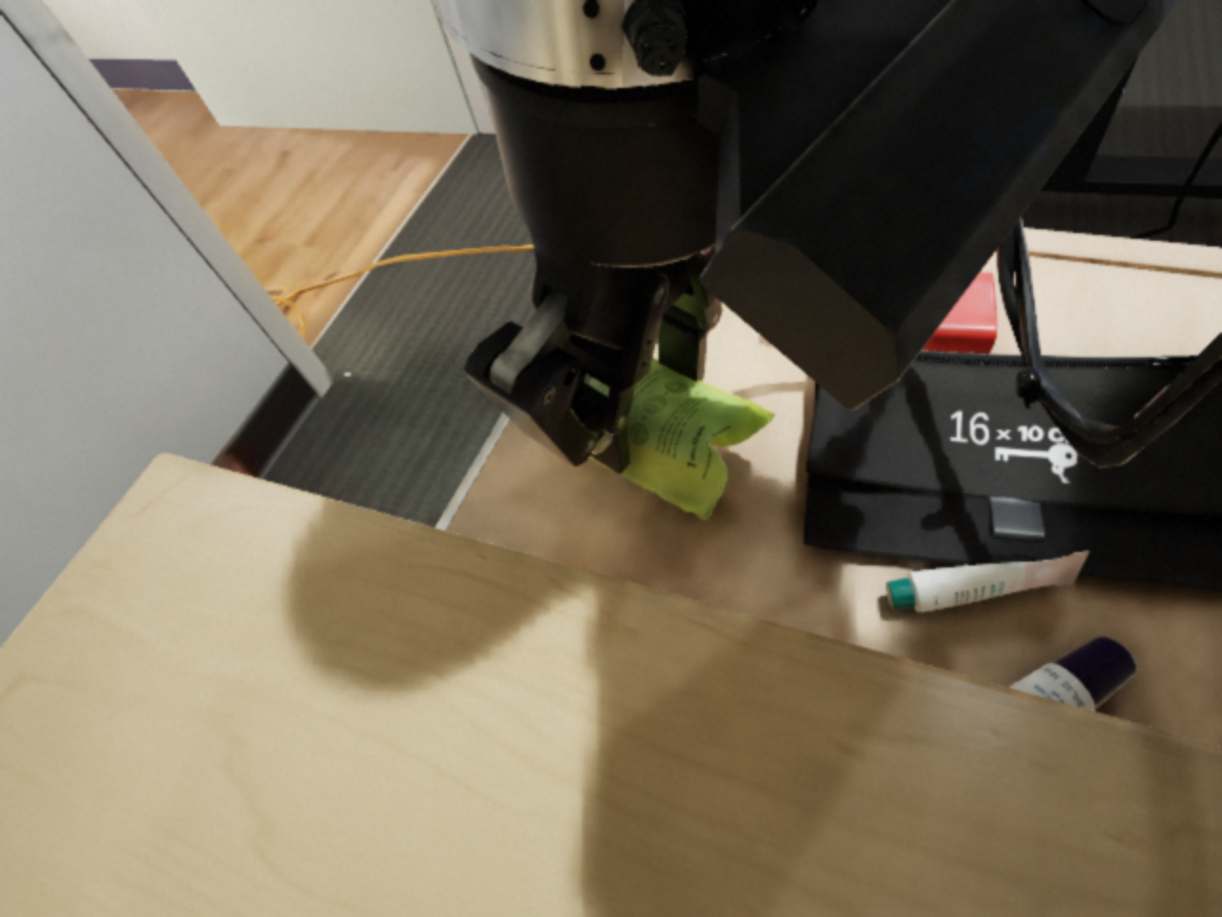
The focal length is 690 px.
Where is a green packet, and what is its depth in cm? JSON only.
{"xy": [667, 446], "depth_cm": 29.0}
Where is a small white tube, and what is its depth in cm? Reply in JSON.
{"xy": [948, 579], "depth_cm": 25.8}
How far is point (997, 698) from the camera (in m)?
0.183
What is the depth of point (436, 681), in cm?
21.2
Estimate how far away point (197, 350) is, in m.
1.115
